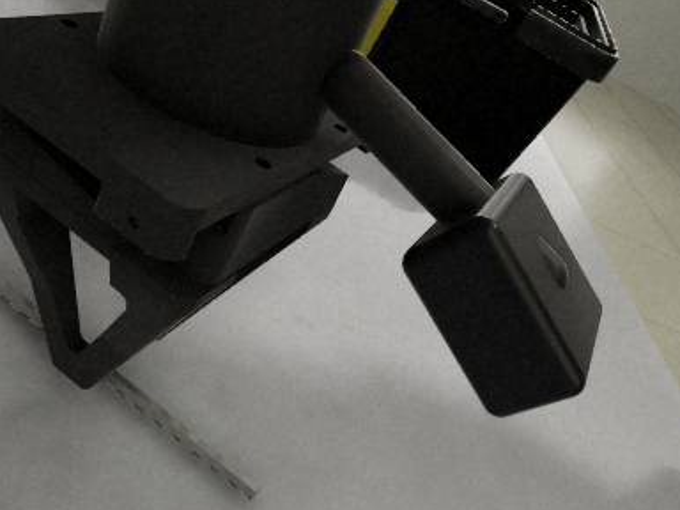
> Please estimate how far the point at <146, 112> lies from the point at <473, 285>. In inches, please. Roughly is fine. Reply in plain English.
Straight line: 3 inches.
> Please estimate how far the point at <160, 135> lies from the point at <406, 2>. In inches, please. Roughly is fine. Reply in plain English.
Straight line: 13 inches.
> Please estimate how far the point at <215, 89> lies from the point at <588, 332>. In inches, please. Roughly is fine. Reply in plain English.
Straight line: 4 inches.
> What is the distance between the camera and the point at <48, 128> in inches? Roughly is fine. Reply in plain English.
About 5 inches.
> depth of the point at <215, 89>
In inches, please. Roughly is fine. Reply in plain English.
Looks like 5 inches.
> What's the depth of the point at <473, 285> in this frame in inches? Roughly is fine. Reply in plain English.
5 inches, roughly.
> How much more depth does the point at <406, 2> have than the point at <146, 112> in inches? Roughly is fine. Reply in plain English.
Roughly 11 inches farther from the camera.
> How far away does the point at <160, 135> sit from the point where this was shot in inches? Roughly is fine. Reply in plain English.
Around 5 inches.
